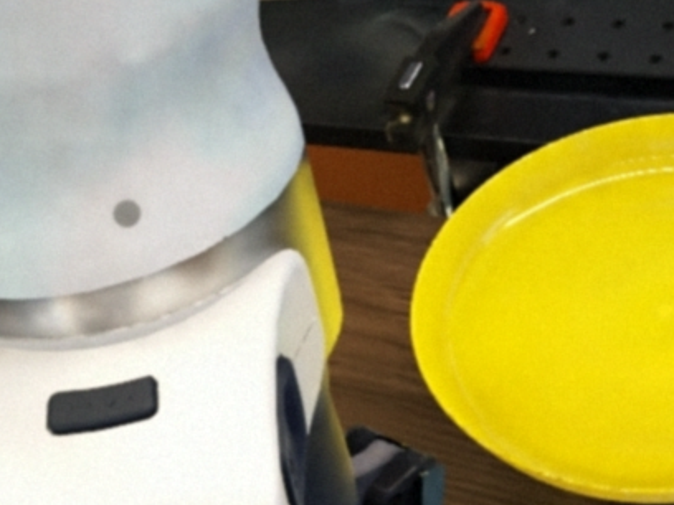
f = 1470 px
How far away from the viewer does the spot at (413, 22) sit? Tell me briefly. Roughly 77.9 centimetres from the viewpoint.
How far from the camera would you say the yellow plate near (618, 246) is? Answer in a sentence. It's about 56.1 centimetres away.
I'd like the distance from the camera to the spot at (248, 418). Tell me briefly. Around 26.9 centimetres.
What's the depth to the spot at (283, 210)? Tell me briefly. About 29.8 centimetres.
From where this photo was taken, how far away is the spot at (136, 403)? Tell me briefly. Approximately 27.3 centimetres.
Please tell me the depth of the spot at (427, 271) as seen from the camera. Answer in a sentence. Its depth is about 55.9 centimetres.
